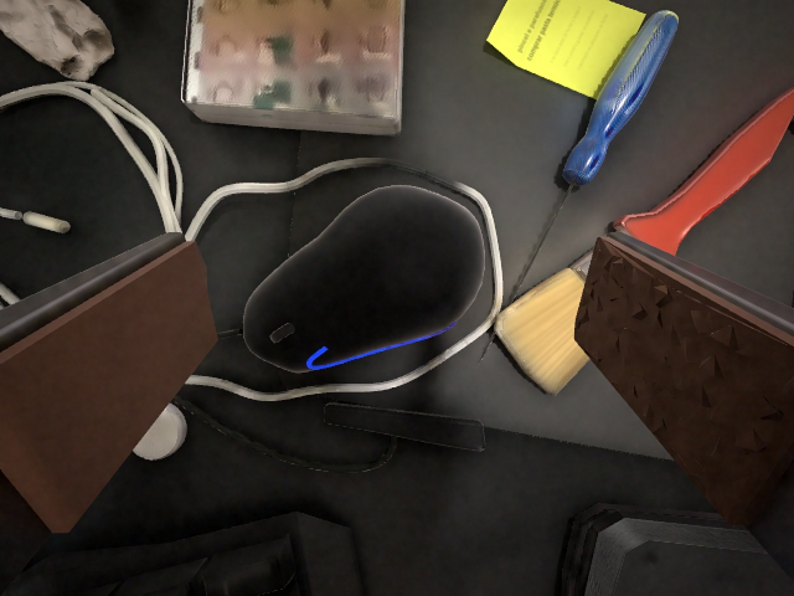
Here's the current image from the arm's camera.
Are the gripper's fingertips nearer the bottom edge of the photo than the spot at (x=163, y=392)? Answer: No.
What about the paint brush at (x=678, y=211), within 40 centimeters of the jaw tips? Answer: yes
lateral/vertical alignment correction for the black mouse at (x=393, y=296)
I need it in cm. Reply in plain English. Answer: To line the gripper up with the black mouse at (x=393, y=296), it should move 0.0 centimeters left and 2.6 centimeters down.
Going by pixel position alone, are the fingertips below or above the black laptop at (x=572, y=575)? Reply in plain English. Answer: The fingertips appear above the black laptop at (x=572, y=575) in the picture.
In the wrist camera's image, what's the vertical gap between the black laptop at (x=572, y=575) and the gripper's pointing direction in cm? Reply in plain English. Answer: In the wrist camera image, the vertical offset of the black laptop at (x=572, y=575) from the gripper's pointing line is 15.1 centimeters down.
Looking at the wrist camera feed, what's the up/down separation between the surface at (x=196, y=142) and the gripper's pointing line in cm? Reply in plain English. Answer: According to the wrist camera, the surface at (x=196, y=142) sits relative to the claw's center line at 2.4 centimeters up.
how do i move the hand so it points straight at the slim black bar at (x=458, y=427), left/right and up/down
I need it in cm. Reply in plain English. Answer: The sideways and vertical offset from the gripper's axis to the slim black bar at (x=458, y=427) is 3.0 centimeters right and 9.7 centimeters down.
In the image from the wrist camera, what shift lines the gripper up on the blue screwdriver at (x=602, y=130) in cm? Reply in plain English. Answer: For the TCP to aim directly at the blue screwdriver at (x=602, y=130), the required in-plane correction is 9.6 centimeters right and 3.0 centimeters up.
